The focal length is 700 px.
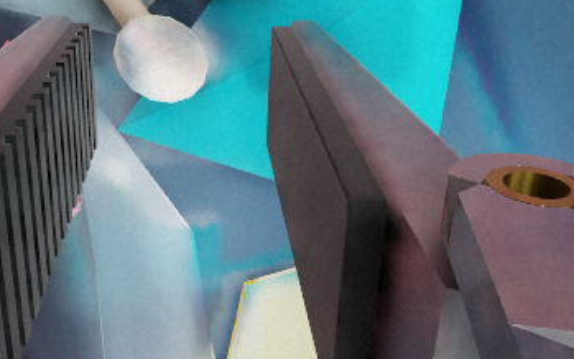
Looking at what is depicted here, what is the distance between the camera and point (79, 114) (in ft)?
0.32

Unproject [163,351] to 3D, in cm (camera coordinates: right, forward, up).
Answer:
(-2.6, 14.5, -3.6)

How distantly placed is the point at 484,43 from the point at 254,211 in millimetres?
56

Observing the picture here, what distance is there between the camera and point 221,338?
0.481ft

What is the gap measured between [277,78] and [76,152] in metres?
0.03

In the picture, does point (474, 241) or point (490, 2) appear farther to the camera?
point (490, 2)

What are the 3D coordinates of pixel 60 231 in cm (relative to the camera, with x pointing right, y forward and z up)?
(-2.7, 8.3, -0.6)

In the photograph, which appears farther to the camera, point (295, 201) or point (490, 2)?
point (490, 2)

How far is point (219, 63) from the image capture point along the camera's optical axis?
137 millimetres

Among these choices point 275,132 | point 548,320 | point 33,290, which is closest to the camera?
point 548,320

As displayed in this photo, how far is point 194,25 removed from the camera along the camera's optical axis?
13.8cm

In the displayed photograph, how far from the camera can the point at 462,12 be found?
5.45 inches

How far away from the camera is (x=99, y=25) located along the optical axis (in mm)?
139

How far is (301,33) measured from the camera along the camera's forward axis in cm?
10.3

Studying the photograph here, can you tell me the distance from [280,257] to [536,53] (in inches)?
2.53

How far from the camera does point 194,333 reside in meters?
0.14

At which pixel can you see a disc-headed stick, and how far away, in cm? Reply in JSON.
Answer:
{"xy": [150, 40], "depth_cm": 12.5}
